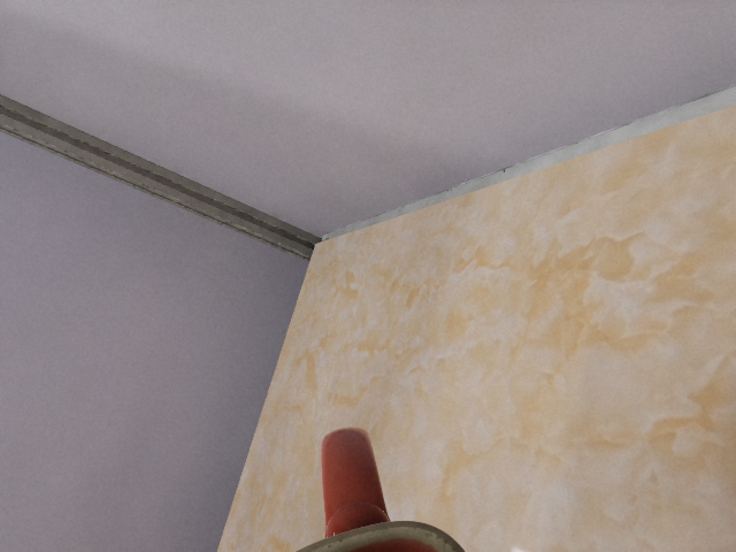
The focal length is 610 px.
Of the spot at (x=315, y=373) and the spot at (x=212, y=430), which one is farther from the camera?
(1) the spot at (x=315, y=373) (2) the spot at (x=212, y=430)
(2) the spot at (x=212, y=430)
Of the spot at (x=424, y=397) and the spot at (x=151, y=541), which one is farther from the camera?
(1) the spot at (x=151, y=541) (2) the spot at (x=424, y=397)
(1) the spot at (x=151, y=541)
Of the spot at (x=87, y=166) and the spot at (x=284, y=20), which one is farther from the camera?
(1) the spot at (x=87, y=166) (2) the spot at (x=284, y=20)
(1) the spot at (x=87, y=166)
